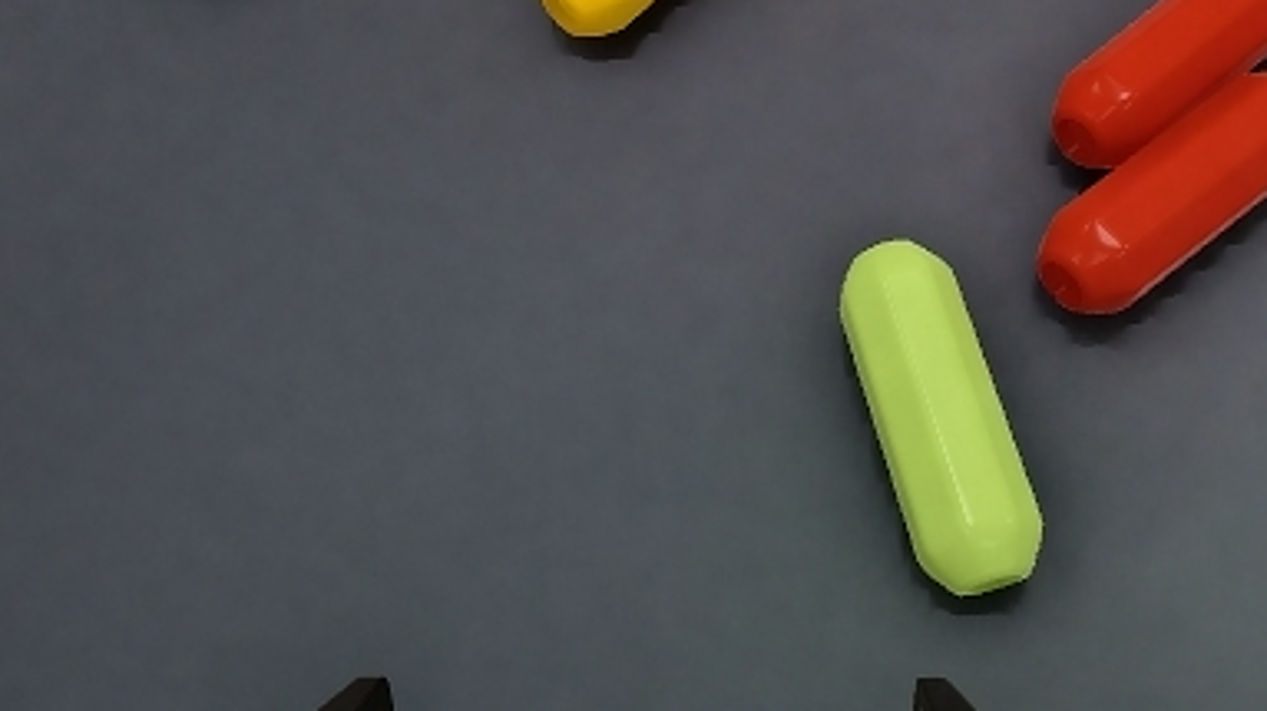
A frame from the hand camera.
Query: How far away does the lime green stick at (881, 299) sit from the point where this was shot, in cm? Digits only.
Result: 17.9
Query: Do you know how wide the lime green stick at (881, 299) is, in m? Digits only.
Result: 0.018
